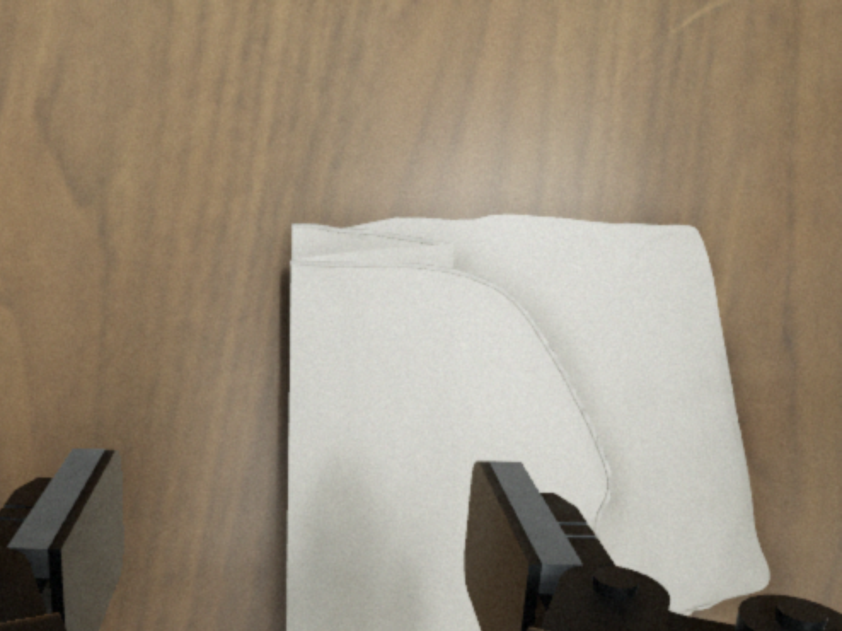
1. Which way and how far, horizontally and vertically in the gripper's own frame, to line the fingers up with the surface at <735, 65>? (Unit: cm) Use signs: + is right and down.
[+11.0, -6.9]
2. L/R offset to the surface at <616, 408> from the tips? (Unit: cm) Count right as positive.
+7.6
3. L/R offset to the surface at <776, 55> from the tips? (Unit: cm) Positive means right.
+12.1
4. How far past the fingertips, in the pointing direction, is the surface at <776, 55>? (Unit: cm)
12.2
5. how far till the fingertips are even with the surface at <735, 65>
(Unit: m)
0.120
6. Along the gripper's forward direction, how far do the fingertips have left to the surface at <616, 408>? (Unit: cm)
8.1
